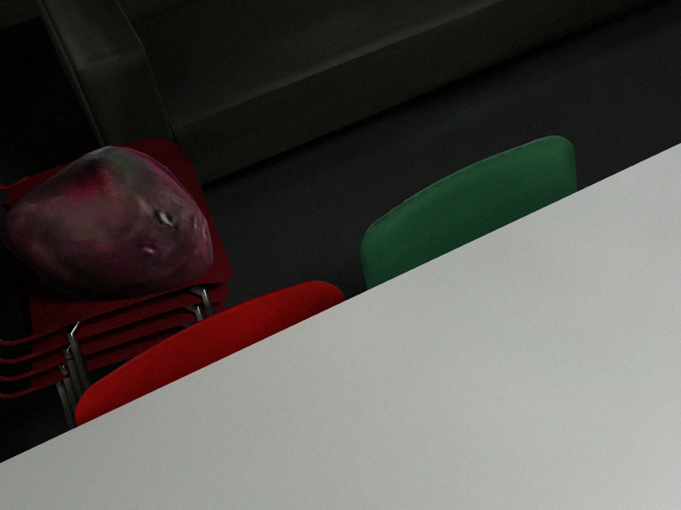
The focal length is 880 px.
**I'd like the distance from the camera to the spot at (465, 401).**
133 cm.

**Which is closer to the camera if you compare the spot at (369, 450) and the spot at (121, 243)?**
The spot at (369, 450).

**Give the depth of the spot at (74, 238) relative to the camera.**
159 cm.

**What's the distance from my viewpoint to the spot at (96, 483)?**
129 cm.

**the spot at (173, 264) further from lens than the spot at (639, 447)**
Yes.

